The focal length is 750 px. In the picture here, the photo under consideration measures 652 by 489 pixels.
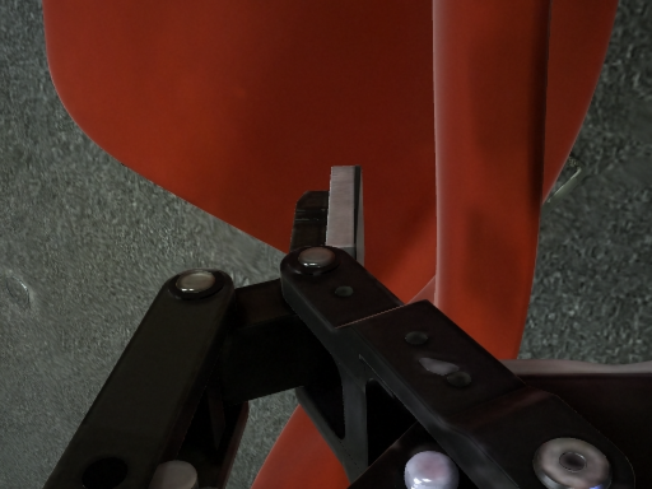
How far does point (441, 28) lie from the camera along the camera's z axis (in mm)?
172

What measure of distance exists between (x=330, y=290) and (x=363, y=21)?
448 mm

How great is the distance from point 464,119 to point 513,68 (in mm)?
23

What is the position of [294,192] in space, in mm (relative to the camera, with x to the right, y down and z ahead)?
(-26, -43, 622)

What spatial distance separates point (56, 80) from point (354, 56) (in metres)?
0.31

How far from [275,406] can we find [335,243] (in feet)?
4.65

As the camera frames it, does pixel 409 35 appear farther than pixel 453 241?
Yes

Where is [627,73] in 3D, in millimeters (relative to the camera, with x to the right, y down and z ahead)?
(347, -197, 868)

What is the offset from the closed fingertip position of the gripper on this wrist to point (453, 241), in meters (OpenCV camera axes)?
(-0.009, 0.011, 0.018)

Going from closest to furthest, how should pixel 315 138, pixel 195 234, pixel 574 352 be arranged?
pixel 315 138
pixel 574 352
pixel 195 234

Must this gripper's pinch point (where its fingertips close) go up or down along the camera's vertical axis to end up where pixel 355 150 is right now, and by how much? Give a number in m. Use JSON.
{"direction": "up", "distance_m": 0.060}

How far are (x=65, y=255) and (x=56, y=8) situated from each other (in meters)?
1.08

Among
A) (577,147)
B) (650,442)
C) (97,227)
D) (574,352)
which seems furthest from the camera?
(97,227)

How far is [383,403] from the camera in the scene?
101mm

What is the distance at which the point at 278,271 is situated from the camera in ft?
4.34

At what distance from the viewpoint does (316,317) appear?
0.355ft

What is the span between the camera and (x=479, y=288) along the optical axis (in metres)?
0.18

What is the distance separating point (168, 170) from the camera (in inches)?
25.99

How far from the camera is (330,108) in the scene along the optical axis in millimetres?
573

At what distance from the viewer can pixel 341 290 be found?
0.11 metres

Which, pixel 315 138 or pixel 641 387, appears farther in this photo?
pixel 315 138

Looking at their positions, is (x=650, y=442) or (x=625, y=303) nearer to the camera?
(x=650, y=442)

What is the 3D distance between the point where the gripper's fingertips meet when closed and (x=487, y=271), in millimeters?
20

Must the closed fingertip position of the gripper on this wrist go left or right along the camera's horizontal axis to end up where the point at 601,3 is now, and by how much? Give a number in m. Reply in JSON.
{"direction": "right", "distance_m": 0.090}

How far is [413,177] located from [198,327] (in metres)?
0.48

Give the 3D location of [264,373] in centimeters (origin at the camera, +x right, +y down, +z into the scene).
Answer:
(-1.0, 2.1, 12.0)

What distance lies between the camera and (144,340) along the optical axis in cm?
10.3
